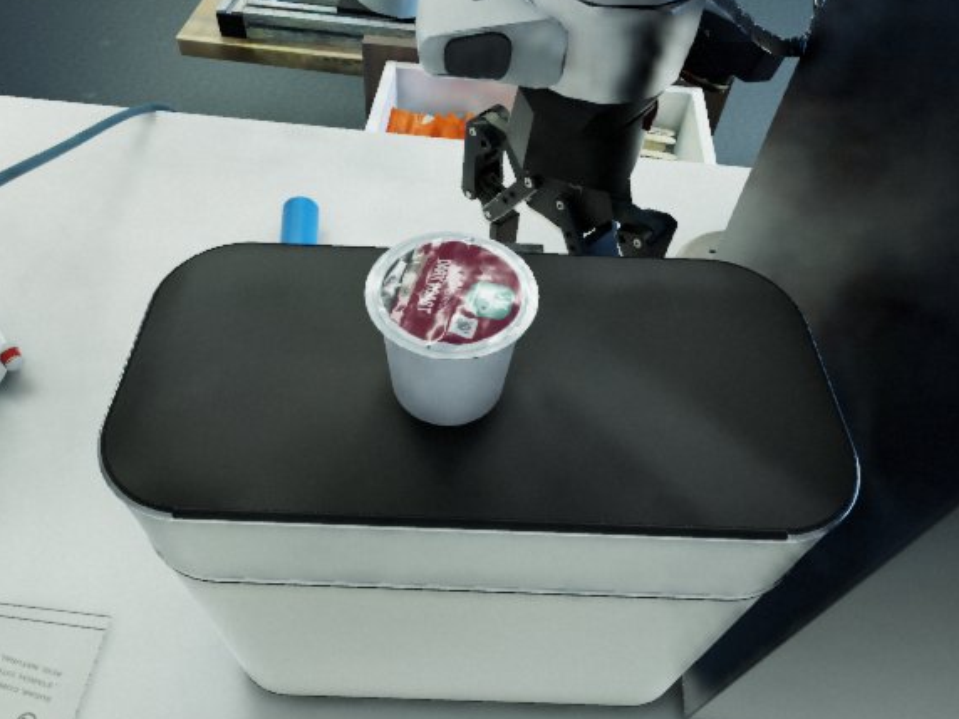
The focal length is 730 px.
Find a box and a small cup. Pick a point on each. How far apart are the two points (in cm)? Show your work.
Box: at (590, 505), depth ≈ 21.9 cm
Small cup: at (451, 290), depth ≈ 21.1 cm
Difference in the image plane ≈ 7.6 cm
Depth difference = 21.9 - 21.1 = 0.8 cm
Distance = sqrt(difference in the image plane^2 + depth difference^2) = sqrt(7.6^2 + 0.8^2) = 7.6 cm
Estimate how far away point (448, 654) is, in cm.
31.6
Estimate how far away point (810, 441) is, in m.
0.235
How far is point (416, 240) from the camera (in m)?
0.224
